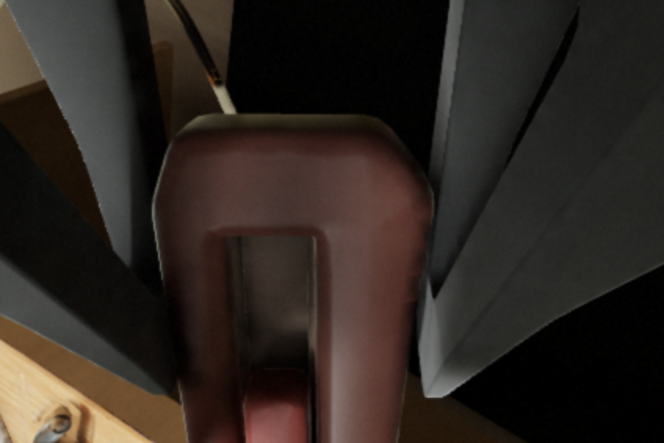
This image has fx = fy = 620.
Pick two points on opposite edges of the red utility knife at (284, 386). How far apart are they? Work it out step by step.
True size ≈ 3.2 cm
Opposite edges: (178, 386), (405, 386)
Apparent size = 405 − 178 = 227 px
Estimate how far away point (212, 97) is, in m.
0.831
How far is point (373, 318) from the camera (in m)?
0.082
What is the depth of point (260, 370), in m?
0.091
